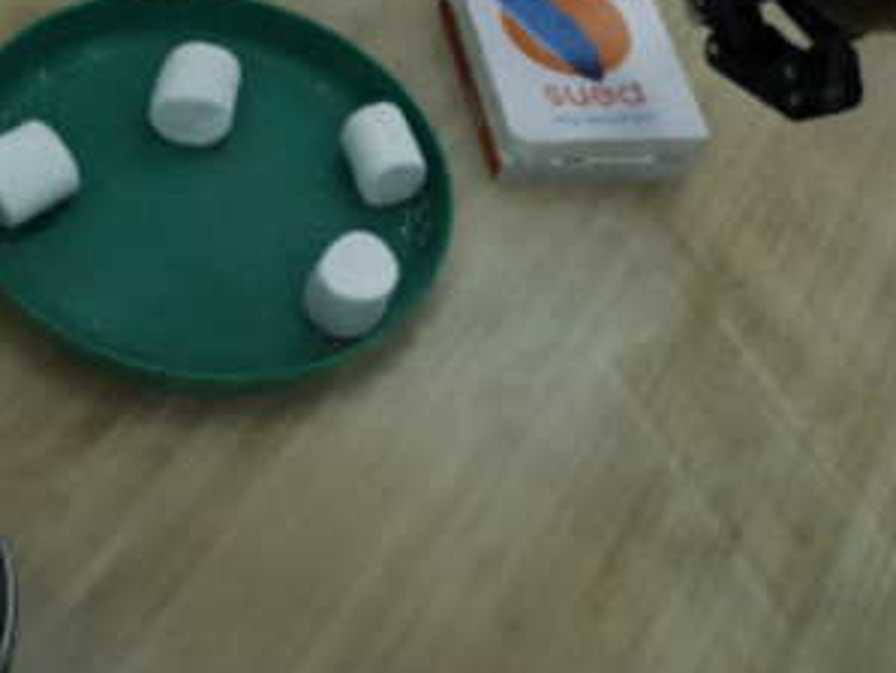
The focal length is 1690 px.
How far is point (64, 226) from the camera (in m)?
0.61
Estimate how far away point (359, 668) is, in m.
0.55
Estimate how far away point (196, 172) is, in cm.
64.4
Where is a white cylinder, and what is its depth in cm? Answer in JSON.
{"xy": [380, 172], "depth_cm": 64.1}
